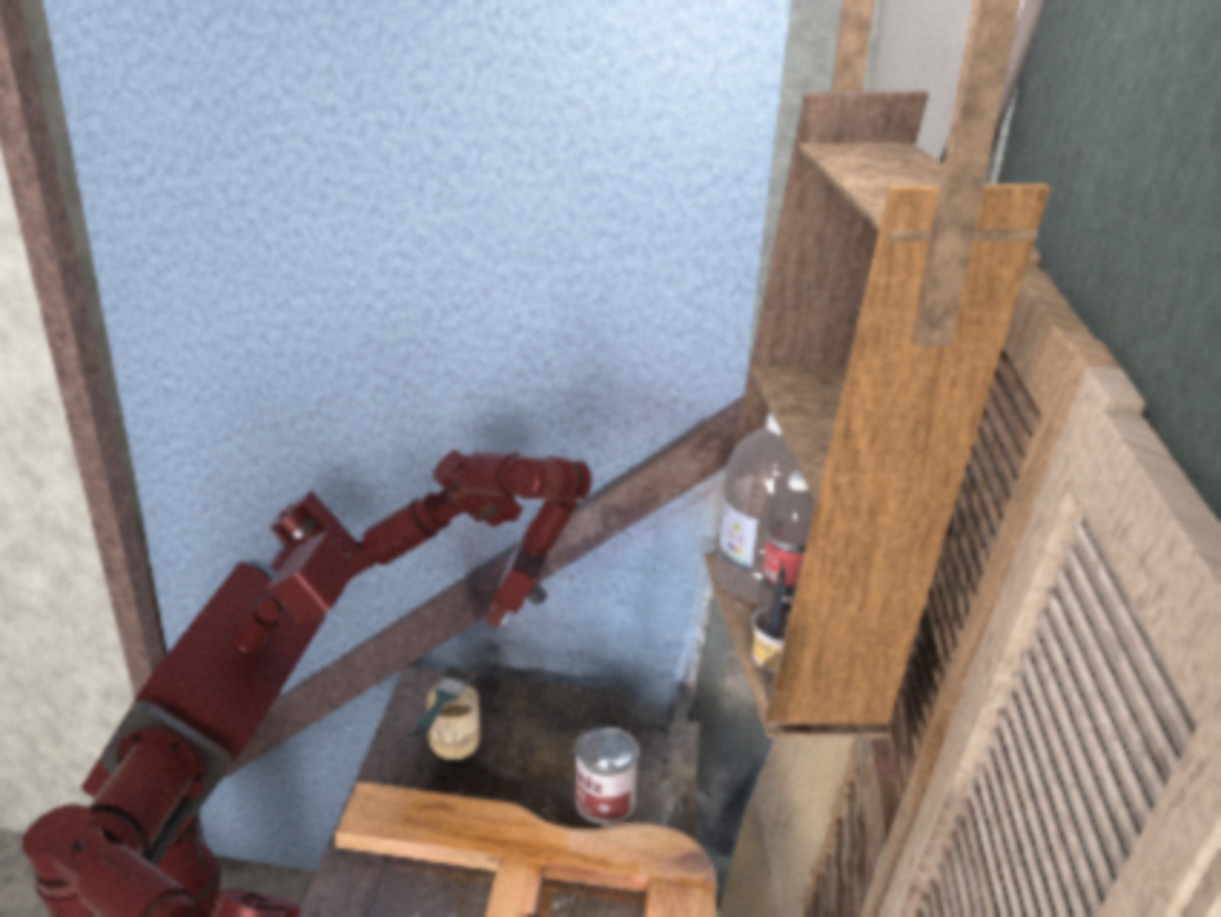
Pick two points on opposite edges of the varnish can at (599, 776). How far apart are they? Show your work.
Actual span ≈ 10.0 cm
Endpoints: (576, 776), (635, 776)
Span in pixels = 635 - 576 = 59 px
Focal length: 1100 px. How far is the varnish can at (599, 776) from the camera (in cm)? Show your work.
Depth = focal length * actual span / span in pixels = 1100 * 10.0 / 59 = 186.4 cm
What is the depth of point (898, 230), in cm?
124.0
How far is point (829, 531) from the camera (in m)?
1.424
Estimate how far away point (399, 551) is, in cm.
190.7
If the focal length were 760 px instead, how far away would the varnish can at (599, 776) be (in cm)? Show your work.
Depth = focal length * actual span / span in pixels = 760 * 10.0 / 59 = 128.8 cm
